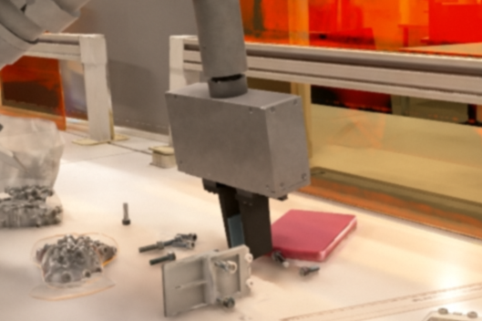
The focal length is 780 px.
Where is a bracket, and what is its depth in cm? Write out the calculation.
Position in the image: (230, 278)
Edge pixels: (203, 251), (210, 305)
Size in pixels = √((210 − 203)² + (305 − 251)²) = 54 px
True size ≈ 4.7 cm
Depth = focal length × true size / size in pixels = 780 × 4.7 / 54 = 67.9 cm
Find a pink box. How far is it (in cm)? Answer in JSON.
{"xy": [330, 228], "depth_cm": 85.0}
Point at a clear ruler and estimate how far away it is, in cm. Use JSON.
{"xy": [329, 319], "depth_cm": 64.0}
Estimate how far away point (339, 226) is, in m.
0.86
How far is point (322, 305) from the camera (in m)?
0.67
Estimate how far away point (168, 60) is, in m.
1.37
